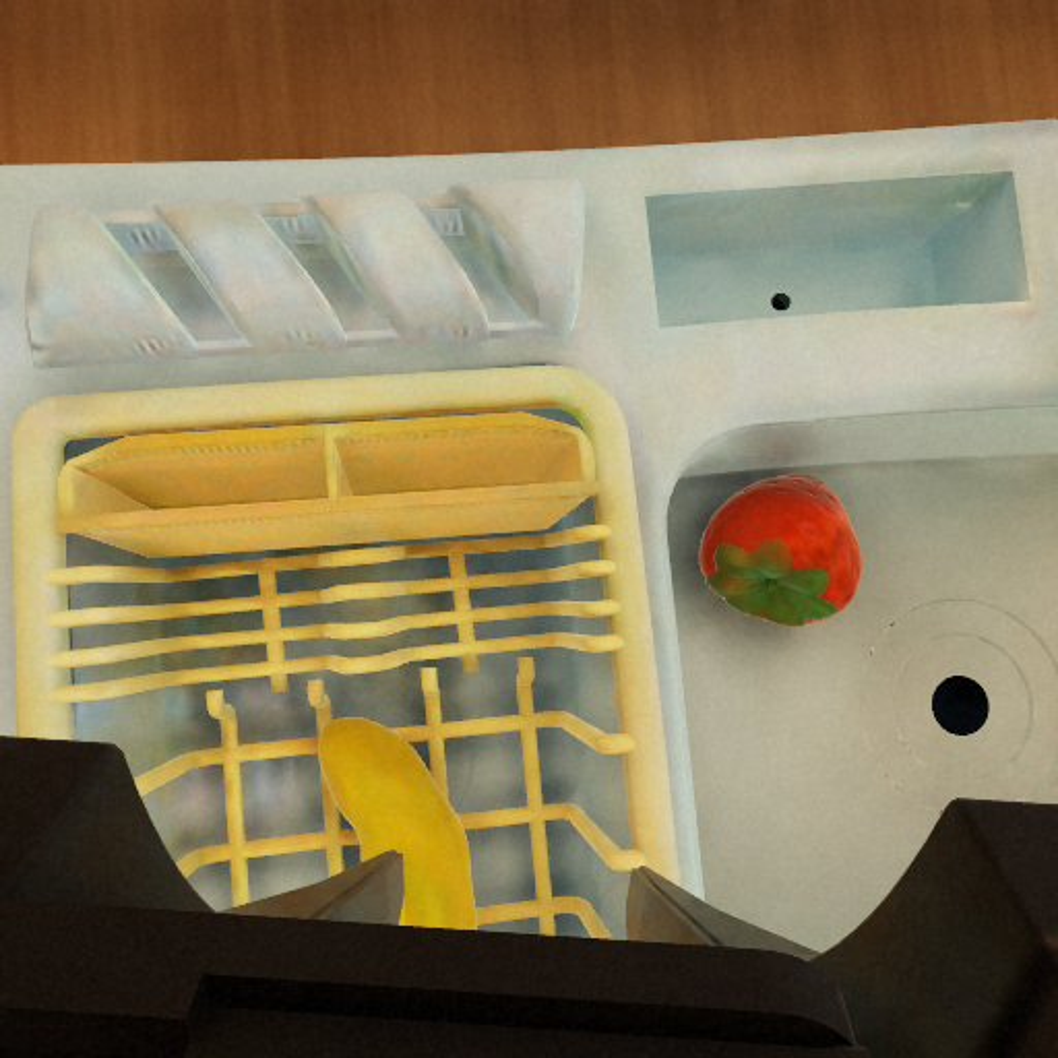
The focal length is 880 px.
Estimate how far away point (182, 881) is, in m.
0.062
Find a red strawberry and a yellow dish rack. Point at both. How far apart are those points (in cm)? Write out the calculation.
Red strawberry: pixel (784, 540), depth: about 22.0 cm
Yellow dish rack: pixel (182, 492), depth: about 21.0 cm
Difference in the image plane: about 14.7 cm
Depth difference = 22.0 - 21.0 = 1.0 cm
Straight-line distance = sqrt(difference in the image plane^2 + depth difference^2) = sqrt(14.7^2 + 1.0^2) = 14.7 cm
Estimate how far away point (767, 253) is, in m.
0.245
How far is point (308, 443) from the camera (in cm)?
18.8
